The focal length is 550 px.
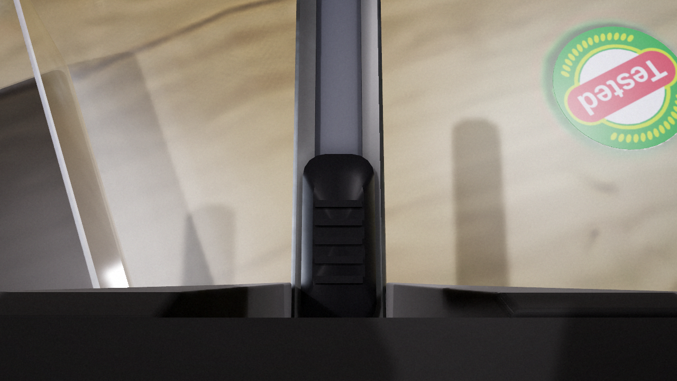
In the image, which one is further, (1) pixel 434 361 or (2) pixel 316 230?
(2) pixel 316 230

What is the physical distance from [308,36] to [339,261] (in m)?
0.06

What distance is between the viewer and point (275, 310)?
0.09 meters

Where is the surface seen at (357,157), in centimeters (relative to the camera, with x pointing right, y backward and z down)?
(0.4, -12.3, -0.7)

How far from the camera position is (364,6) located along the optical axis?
0.445ft

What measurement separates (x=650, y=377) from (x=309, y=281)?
0.08m

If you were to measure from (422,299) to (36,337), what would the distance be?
50 mm

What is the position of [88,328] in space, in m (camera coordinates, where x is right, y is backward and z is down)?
(-0.019, -0.041, 0.010)

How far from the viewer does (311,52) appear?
0.13 meters

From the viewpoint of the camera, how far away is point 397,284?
10.0 cm

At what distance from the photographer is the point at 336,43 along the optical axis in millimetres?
136

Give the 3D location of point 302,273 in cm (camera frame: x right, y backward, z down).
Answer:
(-0.8, -11.7, 1.8)

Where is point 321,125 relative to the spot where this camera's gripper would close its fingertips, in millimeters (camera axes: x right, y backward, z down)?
(-4, -9, -43)

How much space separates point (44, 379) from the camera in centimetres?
3.7

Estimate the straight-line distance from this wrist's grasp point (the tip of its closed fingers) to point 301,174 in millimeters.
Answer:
32

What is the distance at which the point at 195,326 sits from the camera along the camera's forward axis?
0.04 metres

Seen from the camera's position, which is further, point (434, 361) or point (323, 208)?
point (323, 208)

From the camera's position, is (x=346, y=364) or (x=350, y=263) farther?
(x=350, y=263)

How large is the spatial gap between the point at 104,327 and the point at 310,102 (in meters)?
0.09

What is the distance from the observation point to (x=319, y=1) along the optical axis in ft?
0.46

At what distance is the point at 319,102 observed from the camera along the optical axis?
0.13 m

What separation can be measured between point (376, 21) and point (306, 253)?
6.0cm

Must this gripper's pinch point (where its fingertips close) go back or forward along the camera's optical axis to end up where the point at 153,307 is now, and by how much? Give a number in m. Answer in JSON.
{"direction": "back", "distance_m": 0.078}

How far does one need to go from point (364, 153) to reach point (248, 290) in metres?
0.06

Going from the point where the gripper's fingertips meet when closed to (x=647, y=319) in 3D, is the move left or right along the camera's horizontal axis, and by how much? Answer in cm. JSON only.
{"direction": "right", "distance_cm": 2.4}
